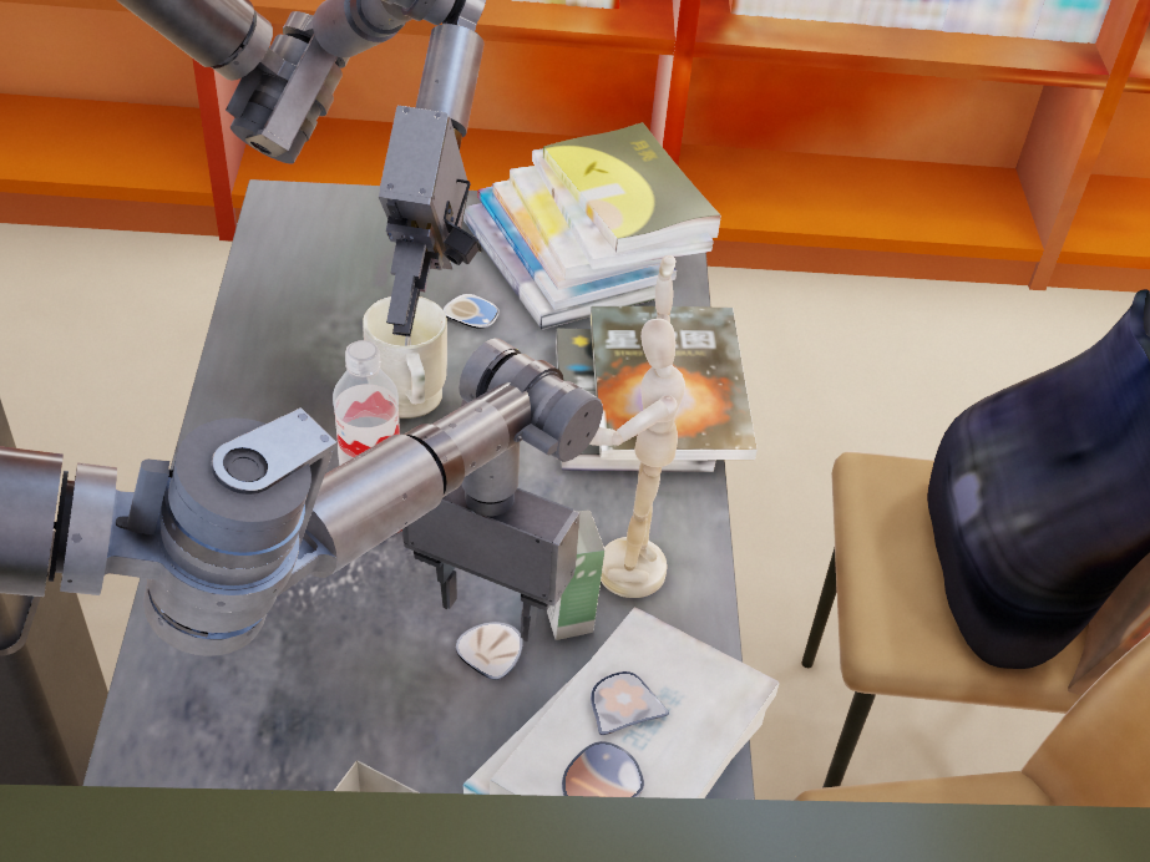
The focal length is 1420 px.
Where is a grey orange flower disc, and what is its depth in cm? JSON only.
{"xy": [619, 694], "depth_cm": 125.7}
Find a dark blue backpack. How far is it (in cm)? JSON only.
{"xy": [1063, 460], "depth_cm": 171.9}
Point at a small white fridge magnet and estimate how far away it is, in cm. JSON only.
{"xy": [495, 642], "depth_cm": 138.1}
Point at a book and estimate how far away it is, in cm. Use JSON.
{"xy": [521, 226], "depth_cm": 175.4}
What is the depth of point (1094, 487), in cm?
167.4
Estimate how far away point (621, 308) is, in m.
1.68
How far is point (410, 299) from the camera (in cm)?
121.2
